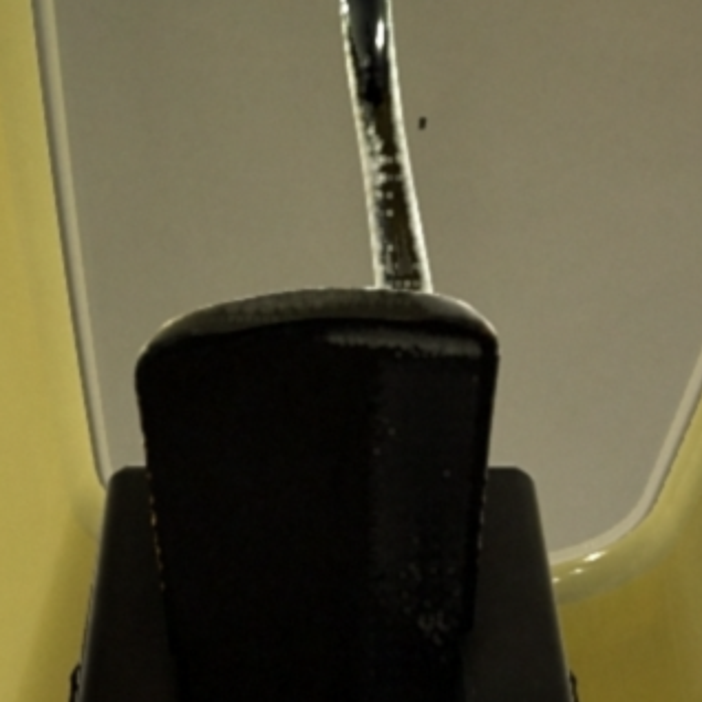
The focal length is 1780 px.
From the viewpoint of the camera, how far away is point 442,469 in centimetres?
9.8

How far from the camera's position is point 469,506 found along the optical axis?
0.101 metres

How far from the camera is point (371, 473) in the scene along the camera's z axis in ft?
0.326

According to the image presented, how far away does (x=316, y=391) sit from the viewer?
0.304ft

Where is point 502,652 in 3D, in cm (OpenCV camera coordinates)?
(0.9, 1.9, 11.0)

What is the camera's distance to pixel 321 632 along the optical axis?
11.2cm

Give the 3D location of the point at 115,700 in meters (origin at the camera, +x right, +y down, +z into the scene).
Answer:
(-0.014, 0.021, 0.106)

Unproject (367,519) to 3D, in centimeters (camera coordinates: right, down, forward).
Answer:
(0.1, 1.0, 10.3)

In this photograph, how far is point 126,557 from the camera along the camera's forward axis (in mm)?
117

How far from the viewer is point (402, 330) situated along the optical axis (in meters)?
0.087

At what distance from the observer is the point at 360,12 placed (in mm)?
193

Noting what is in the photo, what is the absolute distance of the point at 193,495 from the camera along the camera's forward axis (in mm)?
98
